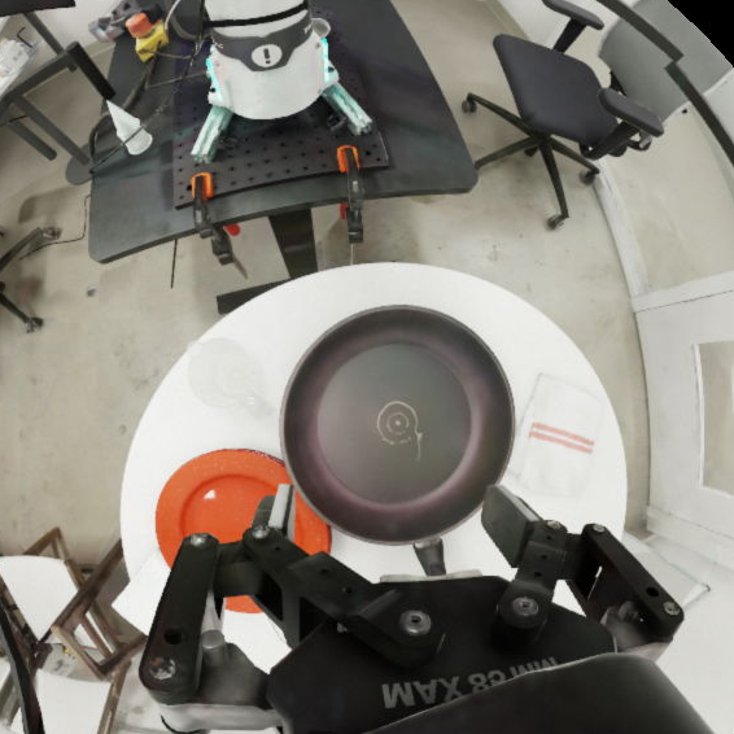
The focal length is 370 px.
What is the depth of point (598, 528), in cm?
10.1
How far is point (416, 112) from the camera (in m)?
0.43
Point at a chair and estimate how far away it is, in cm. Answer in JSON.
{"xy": [82, 730], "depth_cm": 61.7}
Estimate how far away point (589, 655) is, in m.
0.05
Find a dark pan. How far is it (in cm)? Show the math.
Pixel: (398, 376)
Edge pixels: (342, 532), (452, 316)
Size in the image = √((452 - 342)² + (532 - 316)²) = 242 px
True size ≈ 31.7 cm
Depth = focal length · true size / size in the image = 370 · 31.7 / 242 = 48.5 cm
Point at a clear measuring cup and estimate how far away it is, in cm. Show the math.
Pixel: (230, 376)
Edge pixels: (197, 397), (258, 366)
Size in the image = √((258 - 197)² + (397 - 366)²) = 68 px
True size ≈ 8.6 cm
Depth = focal length · true size / size in the image = 370 · 8.6 / 68 = 46.8 cm
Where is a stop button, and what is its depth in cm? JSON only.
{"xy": [148, 40], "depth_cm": 38.1}
